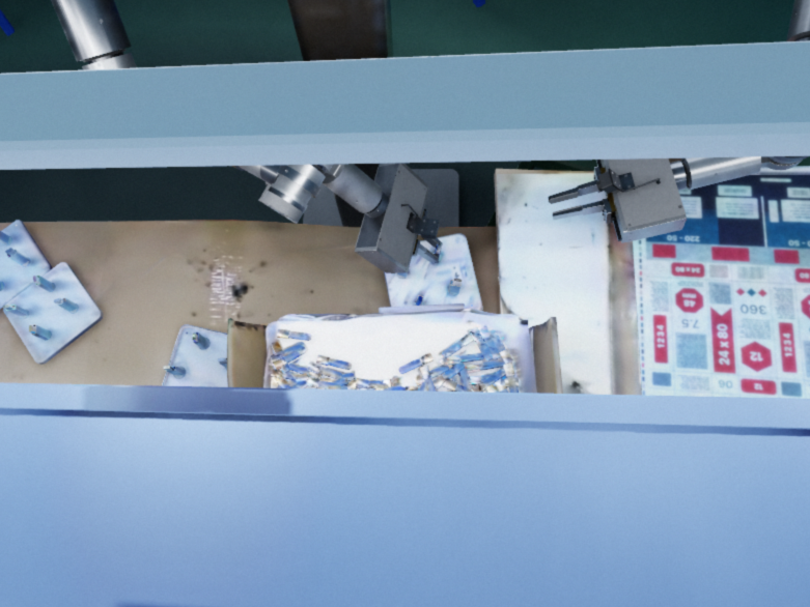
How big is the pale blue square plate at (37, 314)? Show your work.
Real size ~ 14.9 cm
Edges: (18, 335), (86, 288)
Apparent size = sqrt((86 - 18)**2 + (335 - 288)**2) = 83 px
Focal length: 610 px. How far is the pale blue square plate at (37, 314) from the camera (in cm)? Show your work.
Distance from the camera = focal length * real size / apparent size = 610 * 14.9 / 83 = 109.5 cm
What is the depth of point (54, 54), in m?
2.278
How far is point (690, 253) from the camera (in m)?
0.990
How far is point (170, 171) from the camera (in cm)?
207.1
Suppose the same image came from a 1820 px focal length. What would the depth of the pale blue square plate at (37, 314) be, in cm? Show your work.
Distance from the camera = focal length * real size / apparent size = 1820 * 14.9 / 83 = 326.7 cm
